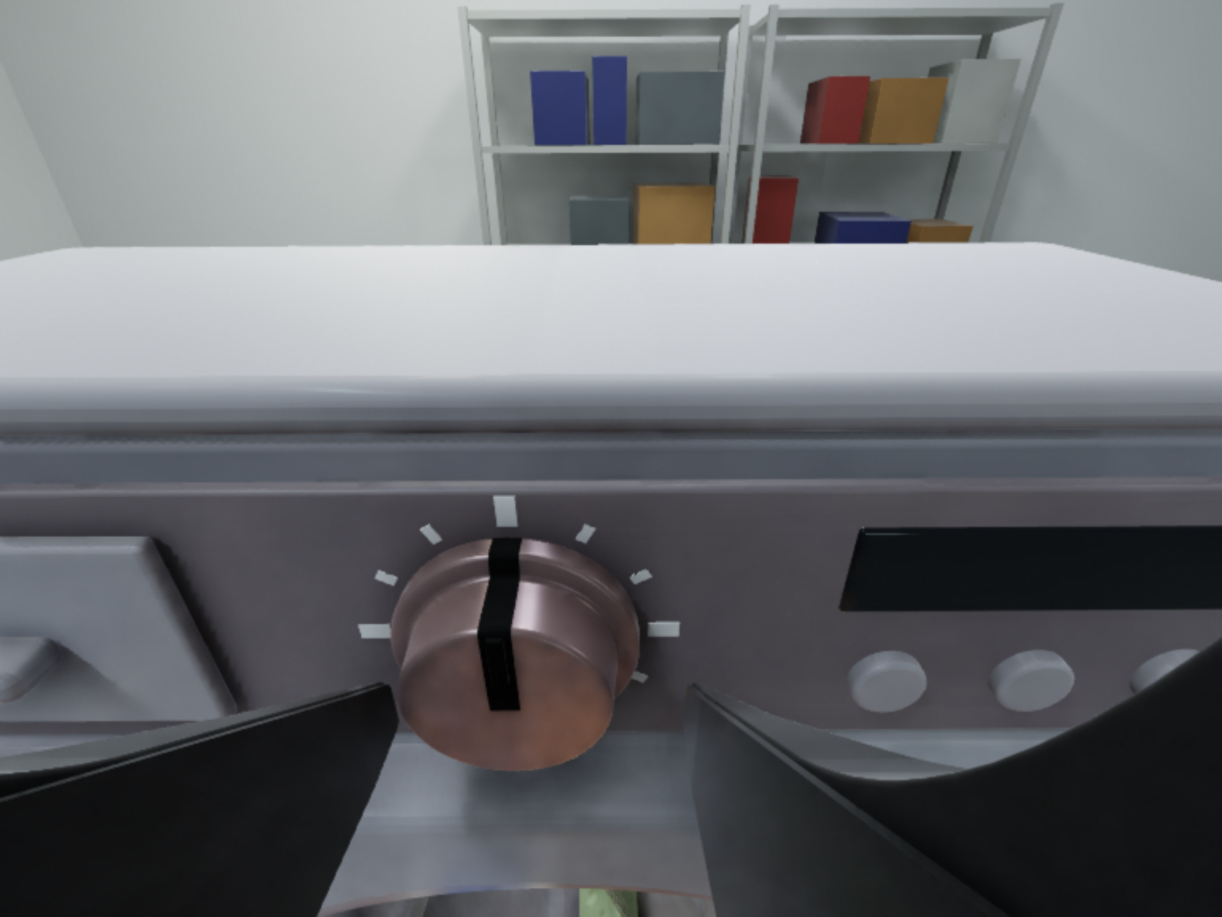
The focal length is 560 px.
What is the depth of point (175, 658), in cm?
11.3
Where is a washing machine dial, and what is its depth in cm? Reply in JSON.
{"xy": [513, 608], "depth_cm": 9.4}
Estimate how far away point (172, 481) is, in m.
0.10
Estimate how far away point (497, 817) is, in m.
0.13
